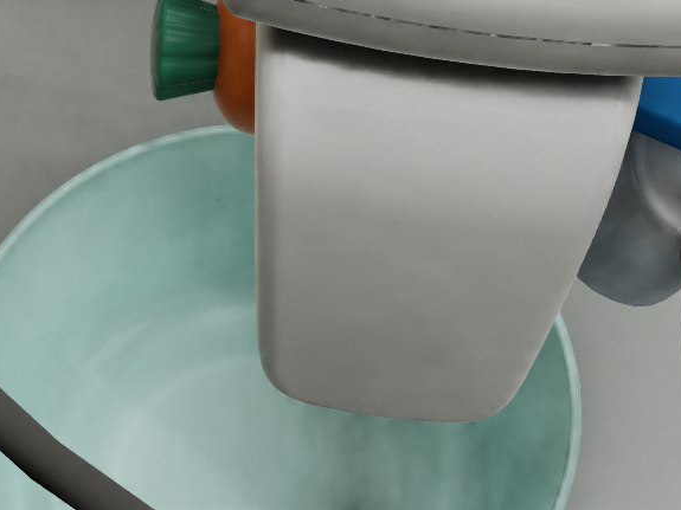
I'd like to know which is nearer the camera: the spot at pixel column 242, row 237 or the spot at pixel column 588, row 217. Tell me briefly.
That's the spot at pixel column 588, row 217.
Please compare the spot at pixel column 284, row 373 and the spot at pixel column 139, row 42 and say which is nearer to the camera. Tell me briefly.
I'd say the spot at pixel column 284, row 373.
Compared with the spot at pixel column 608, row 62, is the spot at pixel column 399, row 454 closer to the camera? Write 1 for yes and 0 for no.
0
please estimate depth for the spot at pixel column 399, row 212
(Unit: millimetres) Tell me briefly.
Depth: 360 mm.
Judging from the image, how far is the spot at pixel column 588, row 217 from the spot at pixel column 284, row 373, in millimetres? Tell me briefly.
~56 mm
